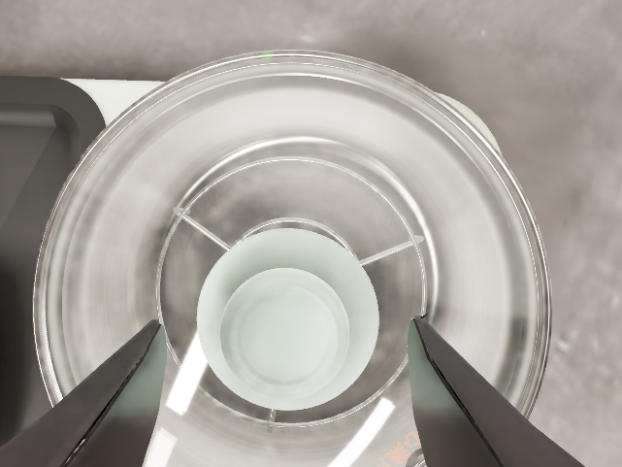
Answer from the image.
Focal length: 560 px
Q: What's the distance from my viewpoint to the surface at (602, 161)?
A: Approximately 32 cm.
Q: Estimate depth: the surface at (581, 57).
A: Depth: 31 cm.
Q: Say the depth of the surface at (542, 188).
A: 31 cm.
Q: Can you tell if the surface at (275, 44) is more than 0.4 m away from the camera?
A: no
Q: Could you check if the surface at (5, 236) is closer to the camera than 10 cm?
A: no
